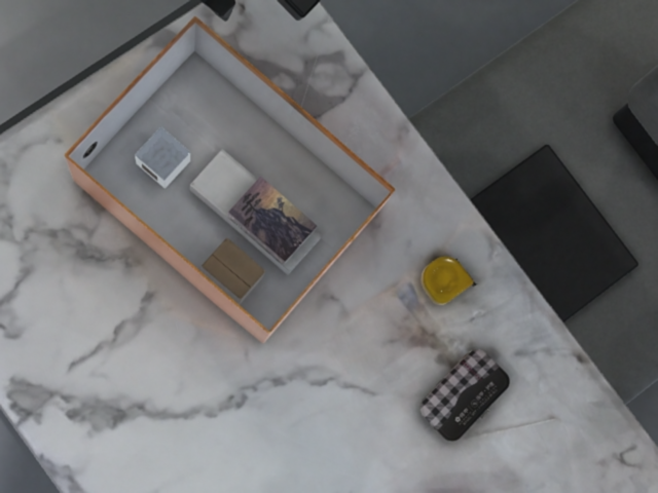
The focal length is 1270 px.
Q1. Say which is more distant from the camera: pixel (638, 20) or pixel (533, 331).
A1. Pixel (638, 20), by depth.

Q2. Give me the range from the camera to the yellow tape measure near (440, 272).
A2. The camera is 1.42 m from the yellow tape measure near (440, 272).

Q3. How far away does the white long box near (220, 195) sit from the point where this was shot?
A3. It's about 1.40 m away.

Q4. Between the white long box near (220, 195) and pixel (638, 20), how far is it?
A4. Roughly 0.68 m.

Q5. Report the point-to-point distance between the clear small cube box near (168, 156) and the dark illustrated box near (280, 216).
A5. It comes to 0.14 m.

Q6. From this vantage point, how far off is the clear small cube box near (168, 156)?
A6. Estimated at 1.39 m.

